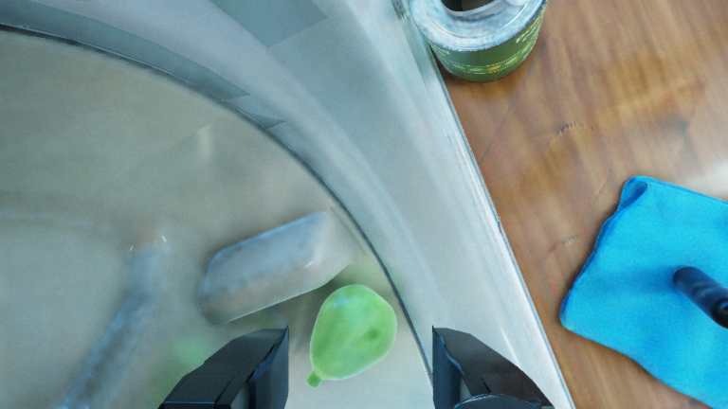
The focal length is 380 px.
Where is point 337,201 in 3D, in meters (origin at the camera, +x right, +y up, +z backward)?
(-0.011, 0.001, -0.159)

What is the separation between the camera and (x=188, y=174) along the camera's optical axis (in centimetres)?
13.9

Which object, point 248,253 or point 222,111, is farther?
point 248,253

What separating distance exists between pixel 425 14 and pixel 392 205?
95 millimetres

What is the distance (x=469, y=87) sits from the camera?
254 mm

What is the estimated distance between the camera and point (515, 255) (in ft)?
0.842

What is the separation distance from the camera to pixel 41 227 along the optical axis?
0.444ft

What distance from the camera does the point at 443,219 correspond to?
176 mm

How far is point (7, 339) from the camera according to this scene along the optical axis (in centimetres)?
11.8

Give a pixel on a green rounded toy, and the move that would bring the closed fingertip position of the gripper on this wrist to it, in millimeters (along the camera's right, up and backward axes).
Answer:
[371, 323], offset (4, 7, -20)

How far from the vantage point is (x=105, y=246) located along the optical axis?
0.505ft

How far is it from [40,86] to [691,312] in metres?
0.306

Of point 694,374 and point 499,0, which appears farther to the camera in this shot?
point 694,374

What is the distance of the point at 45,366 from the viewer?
4.87 inches

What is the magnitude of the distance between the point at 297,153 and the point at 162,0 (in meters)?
0.063

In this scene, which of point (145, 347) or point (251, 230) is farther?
point (251, 230)

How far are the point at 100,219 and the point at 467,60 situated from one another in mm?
181

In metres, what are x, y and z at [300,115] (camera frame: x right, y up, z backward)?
(-0.021, 0.030, -0.126)
